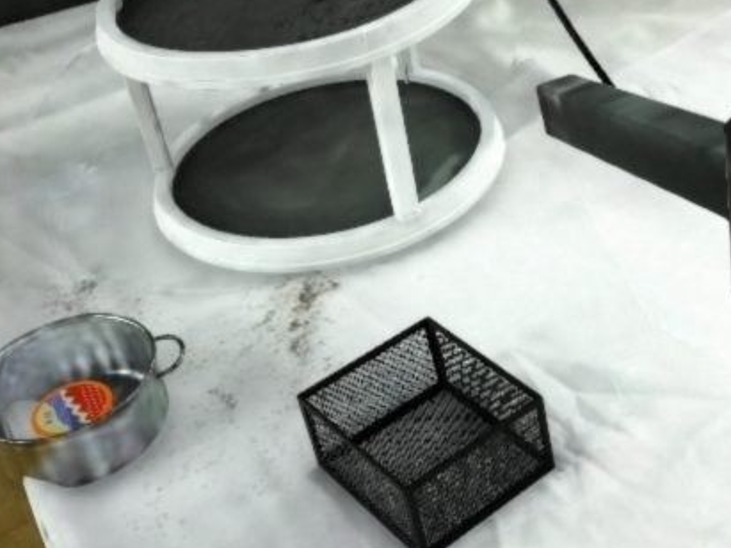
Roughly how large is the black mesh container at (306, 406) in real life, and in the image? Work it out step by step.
Real size ≈ 12.4 cm
Opposite edges: (370, 350), (491, 513)
Size in pixels = sqrt((491 - 370)^2 + (513 - 350)^2) = 203 px
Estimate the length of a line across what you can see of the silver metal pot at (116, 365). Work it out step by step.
Real size ≈ 12.6 cm
Opposite edges: (19, 481), (119, 315)
Size in pixels = sqrt((119 - 19)^2 + (481 - 315)^2) = 194 px
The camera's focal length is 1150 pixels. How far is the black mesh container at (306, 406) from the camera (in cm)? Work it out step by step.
Depth = focal length * real size / size in pixels = 1150 * 12.4 / 203 = 70.2 cm
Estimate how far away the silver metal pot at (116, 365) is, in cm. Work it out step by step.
Depth = focal length * real size / size in pixels = 1150 * 12.6 / 194 = 74.7 cm
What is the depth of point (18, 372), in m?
0.779
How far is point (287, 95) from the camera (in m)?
1.102
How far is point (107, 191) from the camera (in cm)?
102.9
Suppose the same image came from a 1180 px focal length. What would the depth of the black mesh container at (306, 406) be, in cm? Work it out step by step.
Depth = focal length * real size / size in pixels = 1180 * 12.4 / 203 = 72.1 cm
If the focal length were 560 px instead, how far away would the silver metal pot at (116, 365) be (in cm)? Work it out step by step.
Depth = focal length * real size / size in pixels = 560 * 12.6 / 194 = 36.4 cm
